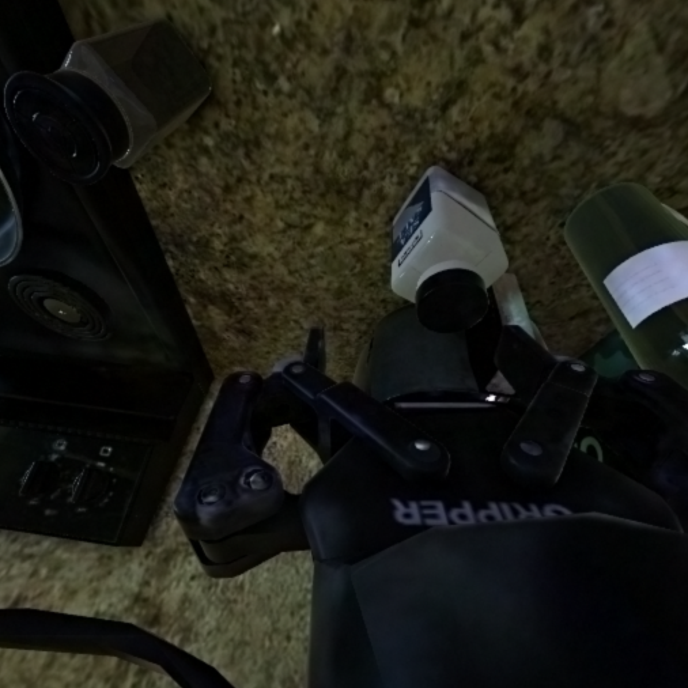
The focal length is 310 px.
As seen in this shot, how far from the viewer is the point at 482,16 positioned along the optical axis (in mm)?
266

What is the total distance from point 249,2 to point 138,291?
337mm

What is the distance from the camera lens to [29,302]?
45.8cm

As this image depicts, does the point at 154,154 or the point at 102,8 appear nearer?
the point at 102,8

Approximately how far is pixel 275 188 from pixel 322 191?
0.180ft

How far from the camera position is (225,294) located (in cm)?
49.5

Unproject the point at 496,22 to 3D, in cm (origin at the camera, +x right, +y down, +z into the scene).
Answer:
(11.5, -24.2, 26.7)

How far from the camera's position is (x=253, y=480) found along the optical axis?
7.0 cm

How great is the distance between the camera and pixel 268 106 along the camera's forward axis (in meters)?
0.315

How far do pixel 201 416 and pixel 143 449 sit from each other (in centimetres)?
15.7

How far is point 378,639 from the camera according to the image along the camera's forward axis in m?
0.035

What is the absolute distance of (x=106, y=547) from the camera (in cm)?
45.3

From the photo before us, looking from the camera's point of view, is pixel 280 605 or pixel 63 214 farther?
pixel 280 605

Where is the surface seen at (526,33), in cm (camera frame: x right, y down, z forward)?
(14.0, -23.7, 27.1)

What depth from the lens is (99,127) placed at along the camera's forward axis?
190mm

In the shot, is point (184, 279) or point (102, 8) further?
point (184, 279)

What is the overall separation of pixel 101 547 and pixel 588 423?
65.3 centimetres
